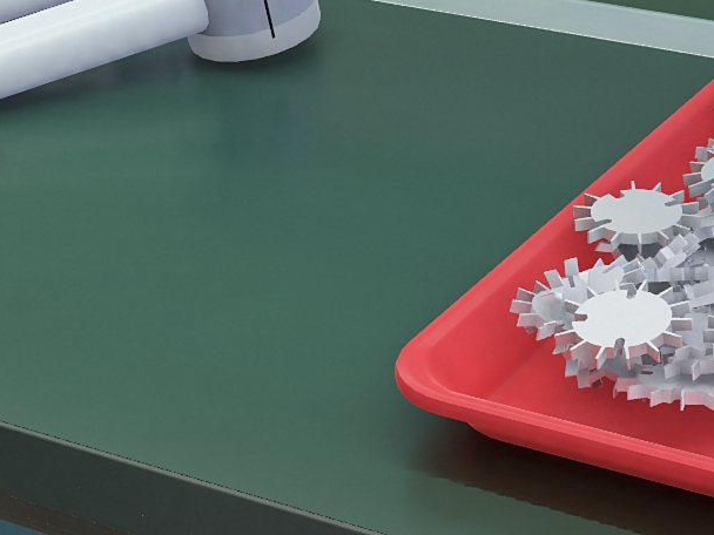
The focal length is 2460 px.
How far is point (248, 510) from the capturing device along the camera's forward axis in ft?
2.67

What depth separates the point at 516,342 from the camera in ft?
2.87

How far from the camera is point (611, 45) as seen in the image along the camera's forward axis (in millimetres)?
1135

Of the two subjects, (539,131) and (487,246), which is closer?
(487,246)

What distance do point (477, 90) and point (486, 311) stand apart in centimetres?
24.7

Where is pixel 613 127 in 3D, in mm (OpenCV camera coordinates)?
(110, -60, 1055)

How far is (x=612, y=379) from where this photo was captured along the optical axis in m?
0.84

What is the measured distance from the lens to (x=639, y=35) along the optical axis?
44.94 inches

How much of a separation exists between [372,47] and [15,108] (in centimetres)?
16.9

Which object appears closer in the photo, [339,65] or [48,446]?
[48,446]

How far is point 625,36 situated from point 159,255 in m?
0.28

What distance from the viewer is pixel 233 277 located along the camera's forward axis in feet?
3.13

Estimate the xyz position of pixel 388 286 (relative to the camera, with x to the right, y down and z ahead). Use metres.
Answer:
(0.012, 0.007, 0.939)

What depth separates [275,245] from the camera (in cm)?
97.6

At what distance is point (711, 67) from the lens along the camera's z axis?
1105mm

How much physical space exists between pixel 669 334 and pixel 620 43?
347 mm

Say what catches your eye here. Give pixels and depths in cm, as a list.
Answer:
- light gray toothed disc (611, 311): 82.8 cm
